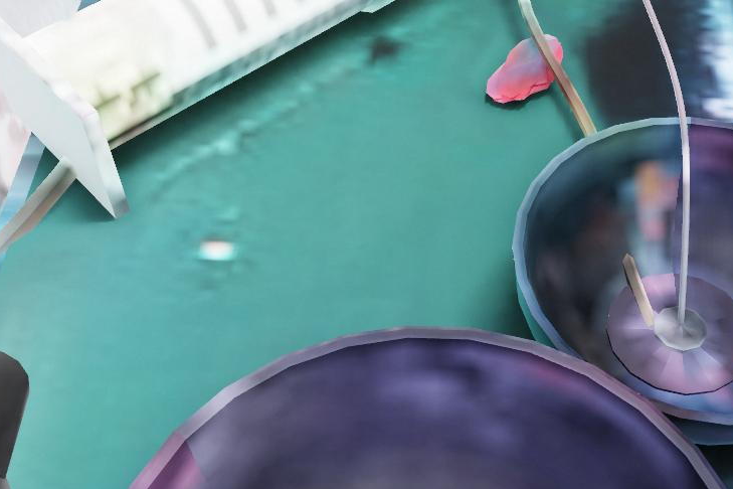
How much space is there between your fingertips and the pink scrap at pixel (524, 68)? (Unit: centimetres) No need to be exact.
About 17 centimetres.
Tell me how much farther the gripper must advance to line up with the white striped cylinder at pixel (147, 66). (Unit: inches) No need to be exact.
About 5 inches.
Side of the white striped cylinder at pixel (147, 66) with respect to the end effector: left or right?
Left.
